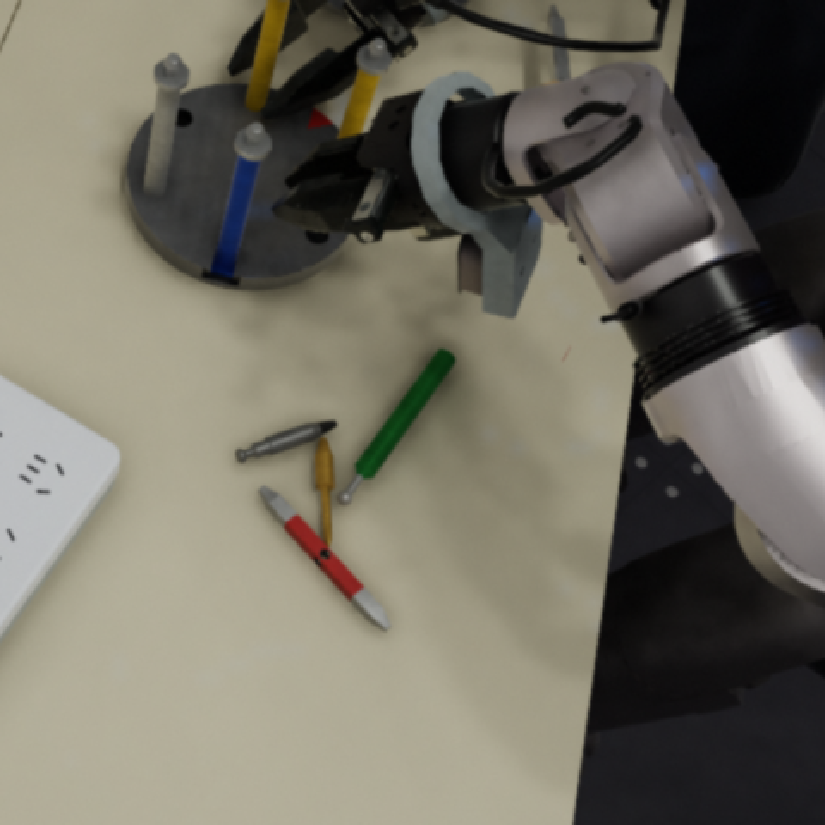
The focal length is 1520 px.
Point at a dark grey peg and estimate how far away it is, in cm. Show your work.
Pixel: (306, 432)
Edges: (235, 457), (336, 423)
Span in the image = sqrt((336 - 235)^2 + (457 - 423)^2) = 107 px
Real span: about 5.8 cm
Distance = focal length * real span / span in the image = 1520 * 5.8 / 107 = 82.4 cm
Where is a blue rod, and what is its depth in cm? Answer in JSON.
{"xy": [253, 143], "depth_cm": 74.0}
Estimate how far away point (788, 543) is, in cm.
55.1
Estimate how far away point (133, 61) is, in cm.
90.4
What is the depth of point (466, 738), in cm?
73.4
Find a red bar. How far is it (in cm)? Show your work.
Pixel: (354, 593)
Edges: (261, 488), (388, 628)
Span in the image = sqrt((388 - 261)^2 + (628 - 488)^2) = 189 px
Real span: about 9.5 cm
Distance = focal length * real span / span in the image = 1520 * 9.5 / 189 = 76.4 cm
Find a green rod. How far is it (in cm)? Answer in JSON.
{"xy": [427, 380], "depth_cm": 81.0}
